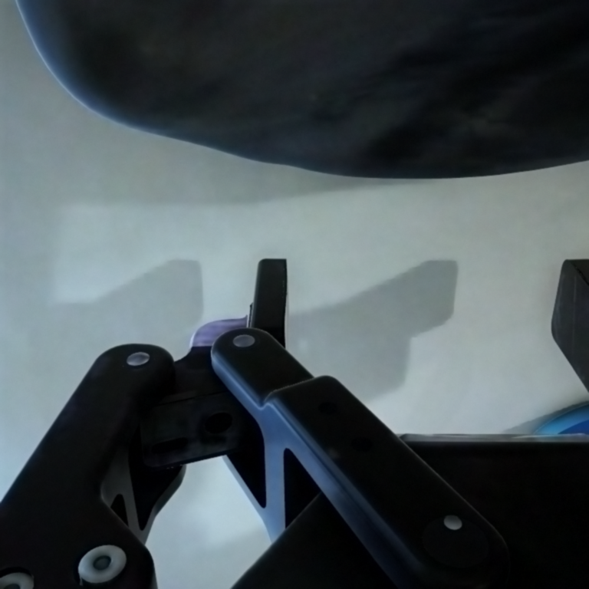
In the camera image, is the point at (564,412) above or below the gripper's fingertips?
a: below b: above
a

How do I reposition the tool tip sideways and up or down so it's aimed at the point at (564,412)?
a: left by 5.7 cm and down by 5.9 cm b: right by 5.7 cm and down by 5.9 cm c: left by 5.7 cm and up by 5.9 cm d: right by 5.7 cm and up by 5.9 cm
b

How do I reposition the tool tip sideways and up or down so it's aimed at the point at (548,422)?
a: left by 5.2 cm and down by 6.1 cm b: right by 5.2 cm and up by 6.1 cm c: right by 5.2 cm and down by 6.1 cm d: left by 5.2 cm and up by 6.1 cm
c

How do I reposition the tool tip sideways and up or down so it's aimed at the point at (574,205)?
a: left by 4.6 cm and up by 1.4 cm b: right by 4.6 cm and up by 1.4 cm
b

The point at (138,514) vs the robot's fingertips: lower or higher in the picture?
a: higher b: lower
b

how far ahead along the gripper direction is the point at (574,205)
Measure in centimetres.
2.2 cm

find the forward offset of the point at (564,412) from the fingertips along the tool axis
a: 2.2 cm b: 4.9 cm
a

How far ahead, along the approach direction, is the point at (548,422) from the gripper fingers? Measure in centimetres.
2.0 cm

